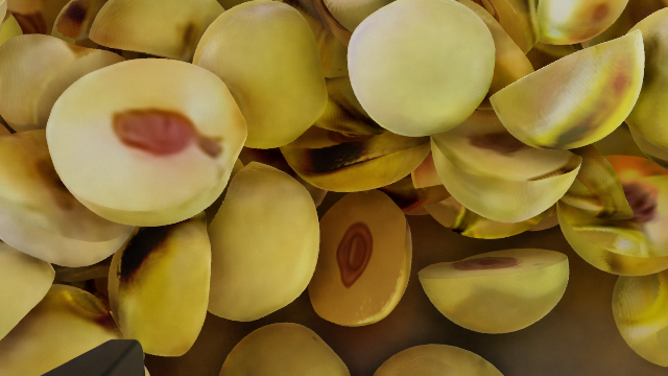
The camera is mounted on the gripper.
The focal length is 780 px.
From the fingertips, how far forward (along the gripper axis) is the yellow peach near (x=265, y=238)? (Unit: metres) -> 0.203 m forward.
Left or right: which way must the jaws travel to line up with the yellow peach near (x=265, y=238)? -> Left, I think.
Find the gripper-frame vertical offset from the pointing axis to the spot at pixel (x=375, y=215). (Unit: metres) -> It's 0.061 m down in the gripper's frame.
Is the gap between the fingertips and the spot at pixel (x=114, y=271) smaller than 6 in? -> no
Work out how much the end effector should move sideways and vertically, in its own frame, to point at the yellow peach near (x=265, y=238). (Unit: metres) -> You'd move 0.046 m left and 0.058 m down.
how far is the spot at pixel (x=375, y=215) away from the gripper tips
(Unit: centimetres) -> 24.9 cm from the fingertips.
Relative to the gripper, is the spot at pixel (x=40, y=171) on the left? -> yes
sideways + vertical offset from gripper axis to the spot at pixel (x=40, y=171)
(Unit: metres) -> It's 0.135 m left and 0.029 m down in the gripper's frame.
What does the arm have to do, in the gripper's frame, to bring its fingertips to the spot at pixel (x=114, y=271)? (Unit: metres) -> The fingertips will meet the spot at pixel (x=114, y=271) after a gripper-frame move of 0.106 m left, 0.068 m down and 0.191 m forward.
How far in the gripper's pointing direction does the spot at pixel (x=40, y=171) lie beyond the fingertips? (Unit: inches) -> Roughly 7.9 in ahead of the tips.
